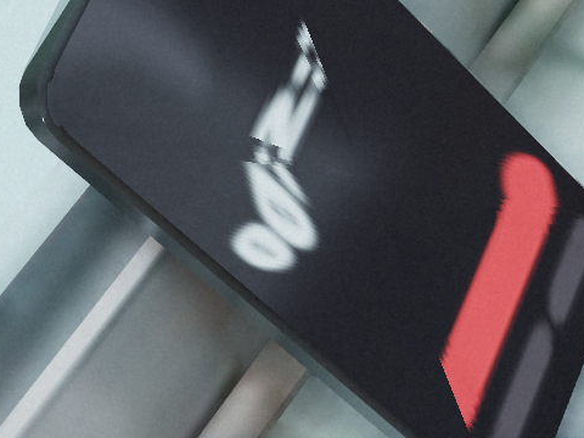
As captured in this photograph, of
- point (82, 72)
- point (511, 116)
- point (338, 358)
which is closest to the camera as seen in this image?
point (82, 72)

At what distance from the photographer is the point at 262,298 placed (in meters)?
0.477

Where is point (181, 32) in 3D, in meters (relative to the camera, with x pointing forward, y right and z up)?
(0.465, -0.020, 0.033)

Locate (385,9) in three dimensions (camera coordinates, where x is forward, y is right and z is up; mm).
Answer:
(502, 18, 41)

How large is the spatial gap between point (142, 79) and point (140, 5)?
0.013 meters

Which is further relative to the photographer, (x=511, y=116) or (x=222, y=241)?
(x=511, y=116)

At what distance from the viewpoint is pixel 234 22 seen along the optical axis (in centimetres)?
47.4

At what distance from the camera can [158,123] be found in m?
0.461

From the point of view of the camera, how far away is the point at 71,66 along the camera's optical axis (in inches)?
17.61

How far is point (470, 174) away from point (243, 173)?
6.2 cm

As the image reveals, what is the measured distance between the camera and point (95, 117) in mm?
451

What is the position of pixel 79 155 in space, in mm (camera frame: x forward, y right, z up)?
(449, -37, 11)

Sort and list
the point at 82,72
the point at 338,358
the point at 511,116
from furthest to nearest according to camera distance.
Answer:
the point at 511,116 > the point at 338,358 > the point at 82,72

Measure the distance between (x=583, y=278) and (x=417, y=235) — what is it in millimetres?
51

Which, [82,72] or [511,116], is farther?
[511,116]

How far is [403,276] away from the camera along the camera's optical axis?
50.3 centimetres

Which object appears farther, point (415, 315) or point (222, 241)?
point (415, 315)

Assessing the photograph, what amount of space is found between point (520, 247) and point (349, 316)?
2.02 inches

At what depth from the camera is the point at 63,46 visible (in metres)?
0.447

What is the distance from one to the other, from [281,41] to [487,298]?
74 mm

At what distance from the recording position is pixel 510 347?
0.524m

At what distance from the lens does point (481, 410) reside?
0.518 meters

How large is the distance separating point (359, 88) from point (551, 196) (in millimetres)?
59
